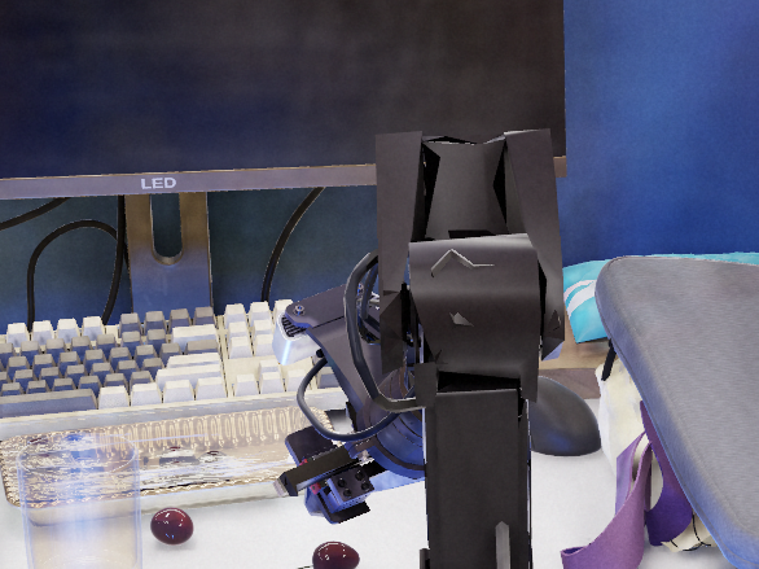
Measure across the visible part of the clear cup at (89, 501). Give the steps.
Physical size ≈ 7.6 cm
Edges: (20, 504), (139, 499)
Apparent size = √((139 − 20)² + (504 − 499)²) = 119 px
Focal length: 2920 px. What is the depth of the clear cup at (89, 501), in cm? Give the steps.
Distance = focal length × physical size ÷ apparent size = 2920 × 7.6 ÷ 119 = 186.5 cm
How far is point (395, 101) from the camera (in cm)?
217.1
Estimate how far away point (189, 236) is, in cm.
227.7
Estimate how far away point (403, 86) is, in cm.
216.8
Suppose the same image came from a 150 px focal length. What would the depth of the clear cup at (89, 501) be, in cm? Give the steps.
Distance = focal length × physical size ÷ apparent size = 150 × 7.6 ÷ 119 = 9.6 cm
